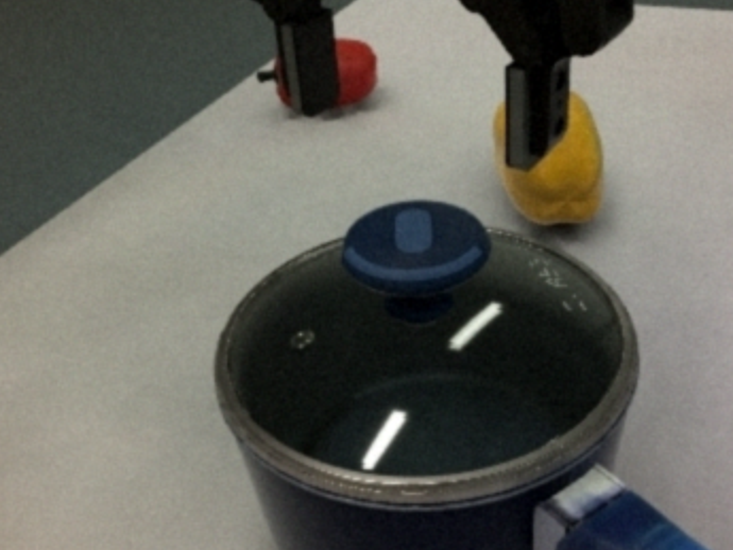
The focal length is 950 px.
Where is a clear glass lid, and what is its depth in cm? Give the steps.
Location: (398, 410)
Opposite edges: (369, 498), (483, 225)
Size in the image = sqrt((483 - 369)^2 + (498 - 225)^2) = 296 px
Actual size ≈ 11.0 cm
Depth = focal length * actual size / size in the image = 950 * 11.0 / 296 = 35.3 cm
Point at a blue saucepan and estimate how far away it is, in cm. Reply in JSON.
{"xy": [572, 510], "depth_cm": 32.7}
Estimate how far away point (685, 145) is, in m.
0.697
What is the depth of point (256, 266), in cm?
61.3
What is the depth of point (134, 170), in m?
0.747
